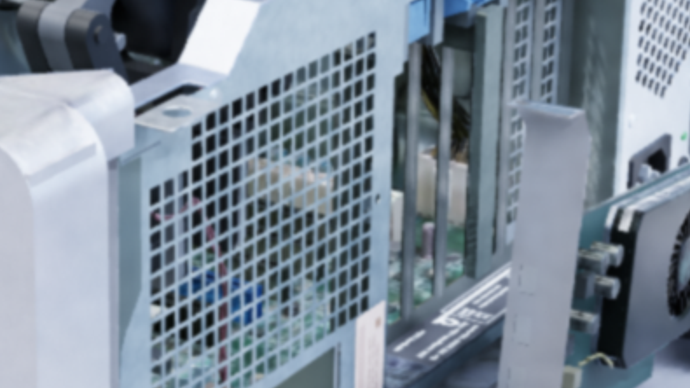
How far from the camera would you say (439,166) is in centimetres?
87.4

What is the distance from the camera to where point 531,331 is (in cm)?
76.7

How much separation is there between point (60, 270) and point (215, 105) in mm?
73

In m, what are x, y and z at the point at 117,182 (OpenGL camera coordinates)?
(-0.056, 0.003, -0.681)

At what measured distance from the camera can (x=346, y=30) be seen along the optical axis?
76.4 centimetres

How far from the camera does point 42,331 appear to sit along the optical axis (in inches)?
25.08

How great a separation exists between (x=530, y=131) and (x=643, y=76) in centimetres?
20.0

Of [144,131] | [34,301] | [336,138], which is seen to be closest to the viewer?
[34,301]

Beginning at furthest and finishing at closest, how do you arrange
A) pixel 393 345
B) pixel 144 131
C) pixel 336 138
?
pixel 393 345, pixel 336 138, pixel 144 131

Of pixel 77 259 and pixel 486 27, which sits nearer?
pixel 77 259

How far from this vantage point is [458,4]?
2.655 feet

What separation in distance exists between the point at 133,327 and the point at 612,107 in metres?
0.285

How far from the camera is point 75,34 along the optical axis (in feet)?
2.506

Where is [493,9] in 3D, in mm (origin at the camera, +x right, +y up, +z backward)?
(45, 55, -828)

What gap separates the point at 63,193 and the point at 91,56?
14.0 cm

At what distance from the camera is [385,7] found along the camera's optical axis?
2.558 ft

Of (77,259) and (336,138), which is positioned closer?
(77,259)

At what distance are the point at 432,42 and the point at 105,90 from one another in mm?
171

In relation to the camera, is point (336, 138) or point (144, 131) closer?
point (144, 131)

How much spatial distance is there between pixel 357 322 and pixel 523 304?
61mm

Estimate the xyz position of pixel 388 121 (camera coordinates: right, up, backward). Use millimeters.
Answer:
(13, 21, -796)

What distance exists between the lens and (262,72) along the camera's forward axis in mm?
730

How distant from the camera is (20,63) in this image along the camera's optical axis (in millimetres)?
1107
